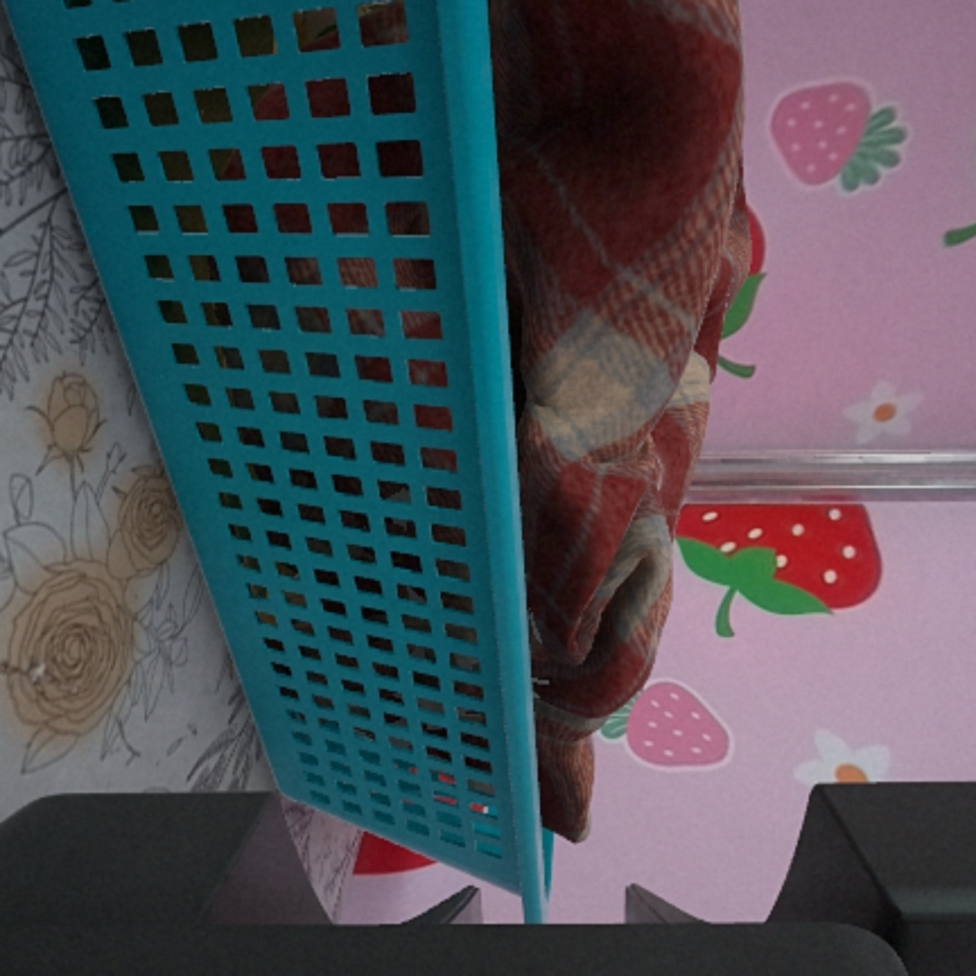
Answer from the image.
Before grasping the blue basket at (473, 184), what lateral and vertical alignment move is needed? You'd go 0.6 in left and 5.5 in up.
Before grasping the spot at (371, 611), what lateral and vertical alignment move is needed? You'd go 2.2 in left and 0.9 in up.
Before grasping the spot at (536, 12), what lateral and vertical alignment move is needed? You'd go 0.2 in left and 6.8 in up.
